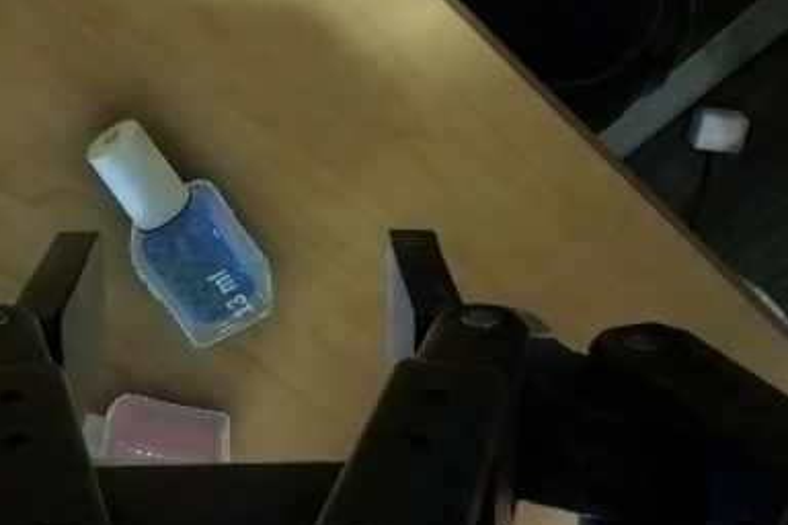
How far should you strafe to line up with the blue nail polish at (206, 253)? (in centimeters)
1.5 cm to the left
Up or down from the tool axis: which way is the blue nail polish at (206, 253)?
down
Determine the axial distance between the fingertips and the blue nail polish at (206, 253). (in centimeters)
12.5 cm
